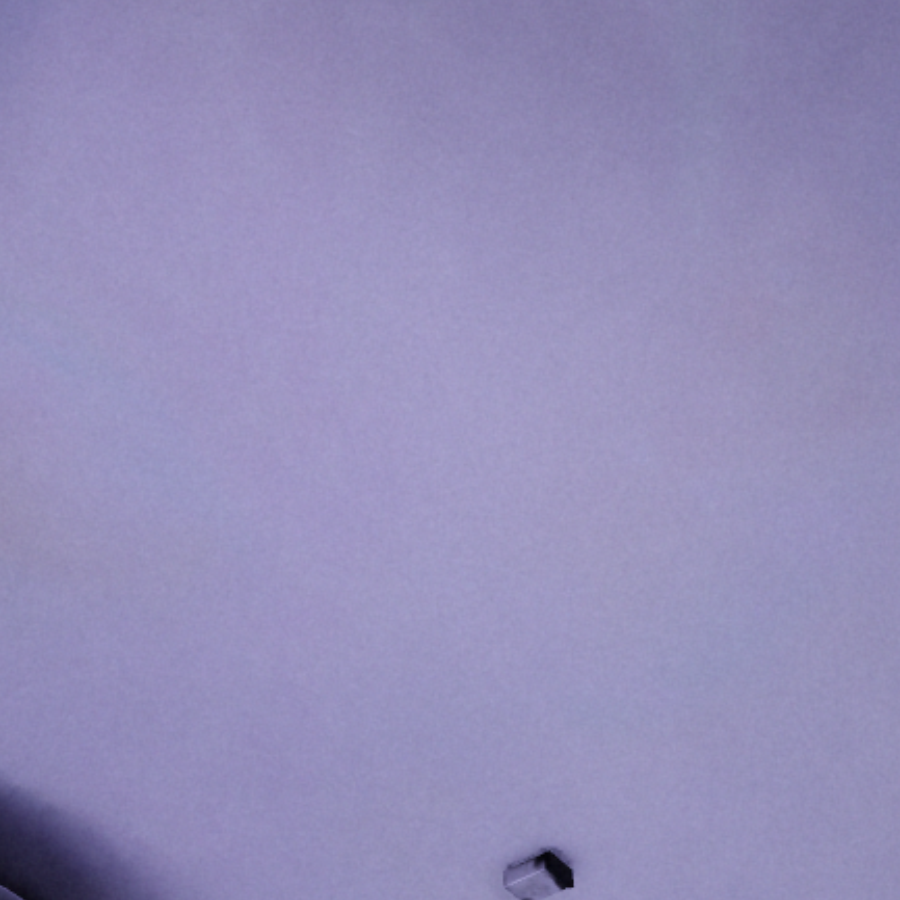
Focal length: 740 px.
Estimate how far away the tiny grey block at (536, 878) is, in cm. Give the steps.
Actual size ≈ 1.9 cm
Opposite edges: (510, 891), (567, 865)
Size in pixels = √((567 − 510)² + (891 − 865)²) = 63 px
Distance = focal length × actual size / size in pixels = 740 × 1.9 / 63 = 22.3 cm
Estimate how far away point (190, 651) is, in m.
0.19
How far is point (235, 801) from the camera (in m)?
0.22
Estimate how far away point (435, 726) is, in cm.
20.5
